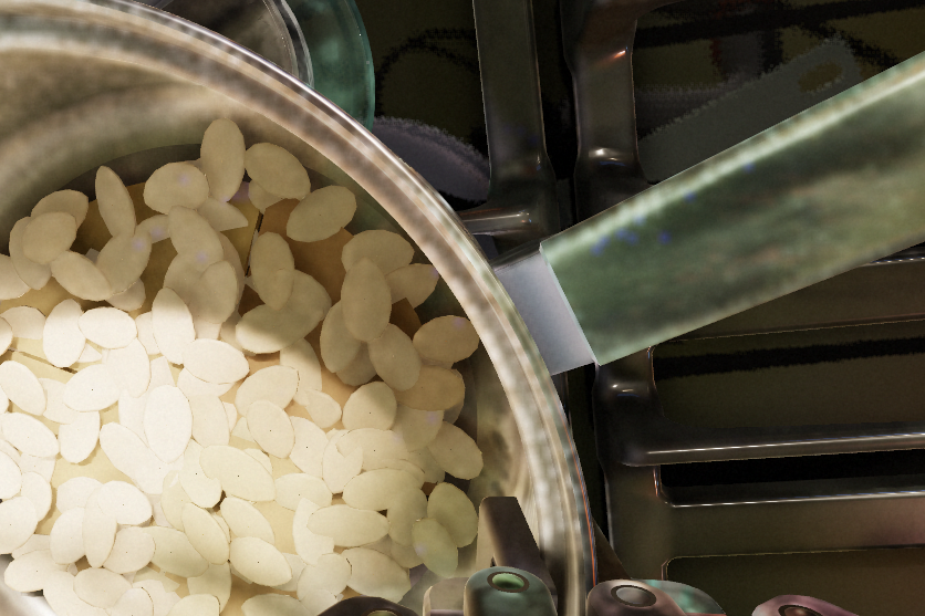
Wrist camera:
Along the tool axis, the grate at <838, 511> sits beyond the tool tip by 78 millimetres.
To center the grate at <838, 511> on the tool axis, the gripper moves 103 millimetres right and 29 millimetres down.
